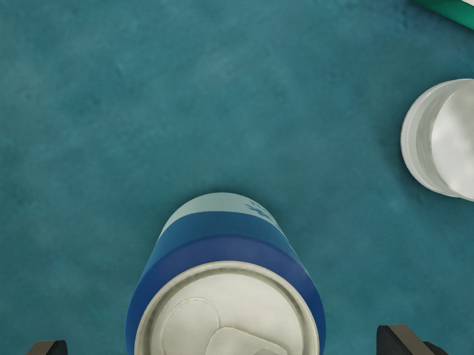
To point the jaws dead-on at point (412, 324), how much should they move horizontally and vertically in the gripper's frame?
Right 4.1 inches, down 1.6 inches.
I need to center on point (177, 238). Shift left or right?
Left.
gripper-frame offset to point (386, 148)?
Right 3.4 inches, up 2.1 inches, forward 4.6 inches.
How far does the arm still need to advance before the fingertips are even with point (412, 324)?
Around 4.6 inches.
